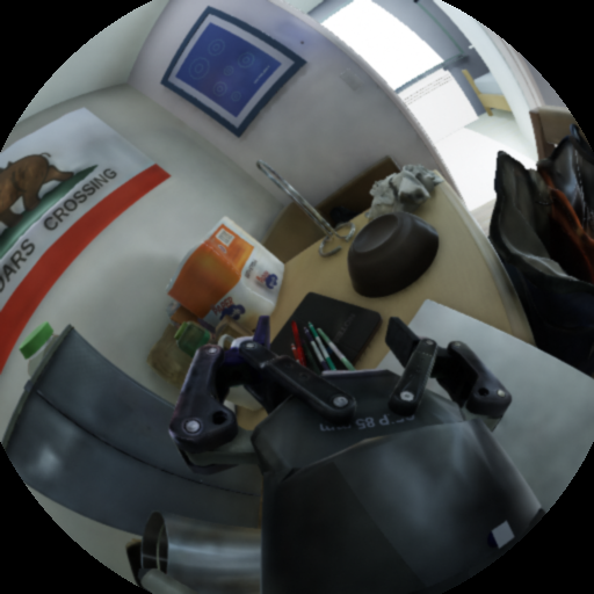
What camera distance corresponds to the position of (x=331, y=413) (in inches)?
2.59

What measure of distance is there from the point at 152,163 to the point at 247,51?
0.830 meters

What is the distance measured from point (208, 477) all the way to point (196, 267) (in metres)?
0.500

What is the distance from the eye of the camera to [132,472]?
159 millimetres

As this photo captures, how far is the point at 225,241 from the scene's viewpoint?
25.89 inches

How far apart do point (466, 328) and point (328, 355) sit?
0.216 m

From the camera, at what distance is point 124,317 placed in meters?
0.630

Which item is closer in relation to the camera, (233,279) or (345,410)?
(345,410)

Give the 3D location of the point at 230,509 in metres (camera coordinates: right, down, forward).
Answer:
(-0.094, 0.299, 0.211)

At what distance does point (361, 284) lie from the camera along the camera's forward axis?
1.265 feet

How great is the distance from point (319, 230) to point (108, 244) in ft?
3.562

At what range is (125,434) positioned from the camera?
0.604 ft

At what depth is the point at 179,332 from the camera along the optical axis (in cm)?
57.0

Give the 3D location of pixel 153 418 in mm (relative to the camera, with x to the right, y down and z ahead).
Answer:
(-187, 158, 227)

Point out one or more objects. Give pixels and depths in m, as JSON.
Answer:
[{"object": "white towel", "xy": [403, 185], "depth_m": 0.399}, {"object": "paper towel pack", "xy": [230, 262], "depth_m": 0.583}, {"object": "bowl", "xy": [381, 255], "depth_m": 0.340}]

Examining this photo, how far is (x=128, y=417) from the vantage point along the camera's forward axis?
0.656ft

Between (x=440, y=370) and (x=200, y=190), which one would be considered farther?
(x=200, y=190)
